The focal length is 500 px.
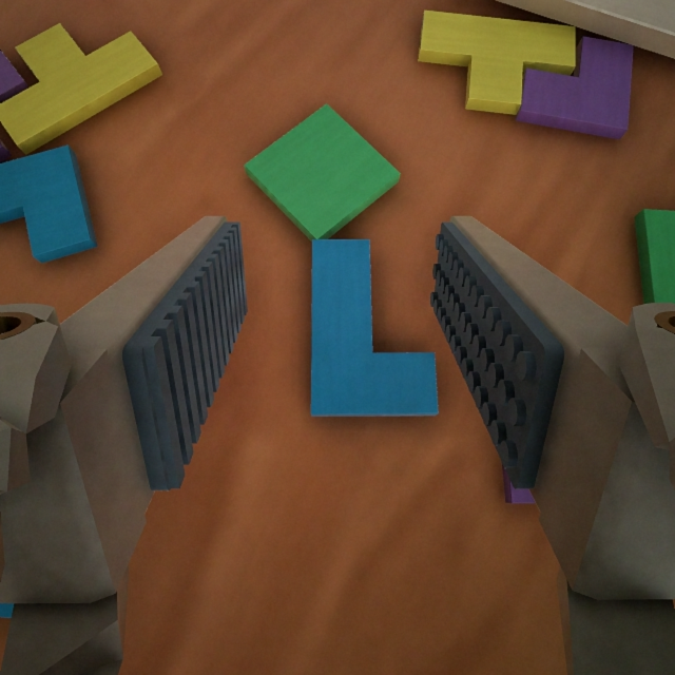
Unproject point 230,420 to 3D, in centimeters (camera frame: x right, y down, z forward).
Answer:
(-2.6, 2.0, 12.1)

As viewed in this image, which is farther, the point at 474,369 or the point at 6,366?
the point at 474,369

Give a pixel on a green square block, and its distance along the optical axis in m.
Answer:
[325,169], 0.134 m

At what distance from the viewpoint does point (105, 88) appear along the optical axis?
0.461 feet

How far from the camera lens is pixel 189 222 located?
13.5 cm

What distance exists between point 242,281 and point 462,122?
0.087 meters

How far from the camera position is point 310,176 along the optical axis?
0.133 m

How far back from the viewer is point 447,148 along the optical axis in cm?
14.2

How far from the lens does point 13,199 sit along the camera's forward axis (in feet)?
0.429

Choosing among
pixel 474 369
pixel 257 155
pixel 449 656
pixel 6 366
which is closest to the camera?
pixel 6 366

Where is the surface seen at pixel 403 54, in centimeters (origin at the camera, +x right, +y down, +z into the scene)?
(2.0, -8.5, 15.1)

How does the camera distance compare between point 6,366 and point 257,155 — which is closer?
point 6,366

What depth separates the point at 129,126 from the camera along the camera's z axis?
0.470ft

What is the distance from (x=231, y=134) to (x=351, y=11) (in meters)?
0.057

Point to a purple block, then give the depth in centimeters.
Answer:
(574,107), 14.0 centimeters

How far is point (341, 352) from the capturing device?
0.395 feet

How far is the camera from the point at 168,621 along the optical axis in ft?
0.358
